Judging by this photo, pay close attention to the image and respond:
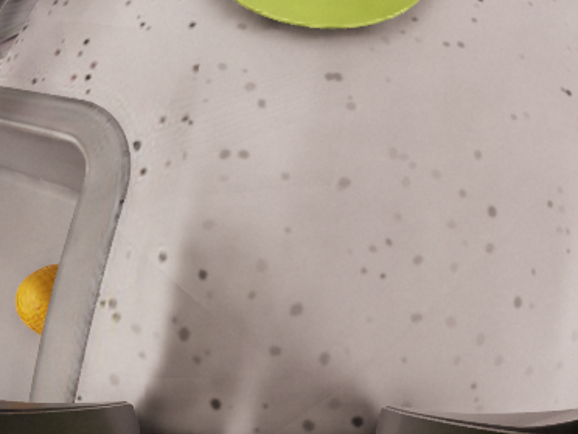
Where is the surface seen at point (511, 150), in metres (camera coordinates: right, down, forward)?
(0.074, -0.020, 0.118)

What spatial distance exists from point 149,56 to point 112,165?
0.041 m

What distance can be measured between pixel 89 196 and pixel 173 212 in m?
0.026

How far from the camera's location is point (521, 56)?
0.125m

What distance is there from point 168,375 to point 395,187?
8.4 cm

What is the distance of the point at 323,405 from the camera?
10.2cm

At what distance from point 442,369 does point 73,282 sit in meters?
0.108

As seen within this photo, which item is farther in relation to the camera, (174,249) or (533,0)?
(533,0)

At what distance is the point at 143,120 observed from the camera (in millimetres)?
118

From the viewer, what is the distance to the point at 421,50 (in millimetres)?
125

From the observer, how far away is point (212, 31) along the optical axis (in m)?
0.125

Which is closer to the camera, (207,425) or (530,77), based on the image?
(207,425)

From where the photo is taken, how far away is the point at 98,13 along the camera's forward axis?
12.8 cm

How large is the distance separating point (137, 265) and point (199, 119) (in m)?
0.048

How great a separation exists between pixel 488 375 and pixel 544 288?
0.032m

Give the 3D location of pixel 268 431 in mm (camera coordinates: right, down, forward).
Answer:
(-5, 59, 100)

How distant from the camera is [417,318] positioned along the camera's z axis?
0.350 feet

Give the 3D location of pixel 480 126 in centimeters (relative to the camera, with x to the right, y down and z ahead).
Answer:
(6.3, -2.8, 11.9)

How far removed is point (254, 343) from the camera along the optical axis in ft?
0.345

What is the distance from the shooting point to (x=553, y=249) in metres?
0.111
